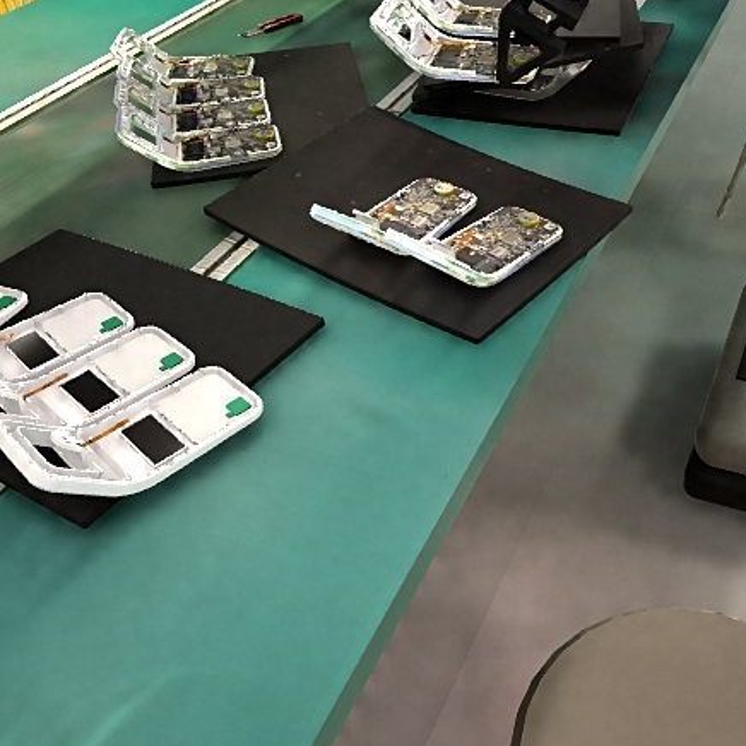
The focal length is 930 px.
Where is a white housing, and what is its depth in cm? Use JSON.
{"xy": [457, 64], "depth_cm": 94.3}
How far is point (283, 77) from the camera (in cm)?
121.4
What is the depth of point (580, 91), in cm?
113.7
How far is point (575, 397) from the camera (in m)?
1.77
